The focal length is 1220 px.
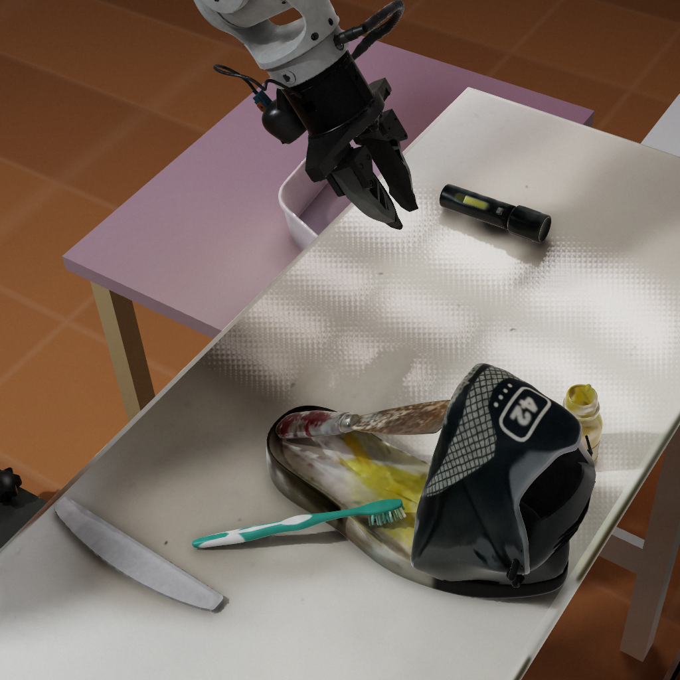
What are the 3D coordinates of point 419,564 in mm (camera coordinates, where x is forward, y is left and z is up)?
(944, -62, -174)

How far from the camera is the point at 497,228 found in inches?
50.79

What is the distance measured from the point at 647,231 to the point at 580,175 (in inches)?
4.40

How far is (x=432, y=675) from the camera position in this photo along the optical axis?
938 millimetres

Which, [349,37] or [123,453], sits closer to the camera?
[349,37]

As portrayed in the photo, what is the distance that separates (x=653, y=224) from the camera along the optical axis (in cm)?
128.2

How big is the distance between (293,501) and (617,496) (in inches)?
10.98

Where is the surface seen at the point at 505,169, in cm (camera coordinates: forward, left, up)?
(135.8, -18.4, 19.0)

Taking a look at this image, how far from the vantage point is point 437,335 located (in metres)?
1.187

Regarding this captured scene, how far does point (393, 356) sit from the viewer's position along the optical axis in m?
1.170

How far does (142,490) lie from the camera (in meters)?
1.074

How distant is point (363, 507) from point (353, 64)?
388mm

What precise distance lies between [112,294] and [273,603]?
83.0cm

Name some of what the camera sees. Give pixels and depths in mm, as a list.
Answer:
- rusty putty knife [305,425]: 1031 mm
- black flashlight [516,222]: 1258 mm
- grey nail file [133,562]: 1018 mm

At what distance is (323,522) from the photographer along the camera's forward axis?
3.415 feet

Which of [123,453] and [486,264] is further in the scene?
[486,264]

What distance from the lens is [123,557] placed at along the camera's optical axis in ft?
3.351

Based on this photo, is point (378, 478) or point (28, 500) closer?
point (378, 478)
